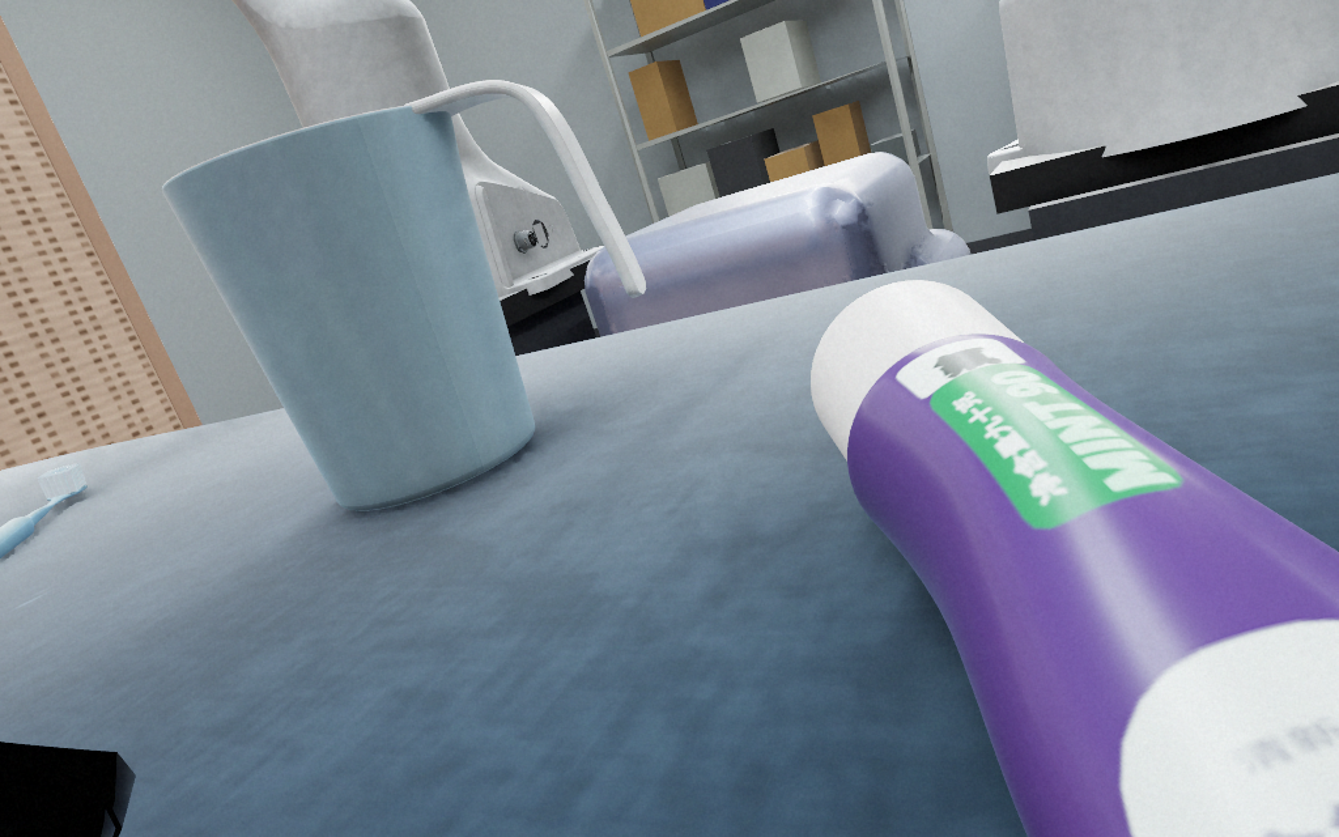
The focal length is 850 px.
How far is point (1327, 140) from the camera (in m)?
0.335
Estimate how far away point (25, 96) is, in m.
1.185
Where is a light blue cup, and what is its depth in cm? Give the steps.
Position in the image: (409, 283)
Endpoints: (342, 117), (525, 443)
Span in the image = sqrt((525 - 342)^2 + (443 - 117)^2) = 374 px
Real span ≈ 10.2 cm
Depth = focal length * real span / span in the image = 850 * 10.2 / 374 = 23.2 cm
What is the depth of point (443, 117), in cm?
23.7
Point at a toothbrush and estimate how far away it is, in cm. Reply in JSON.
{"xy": [64, 487], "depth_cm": 43.5}
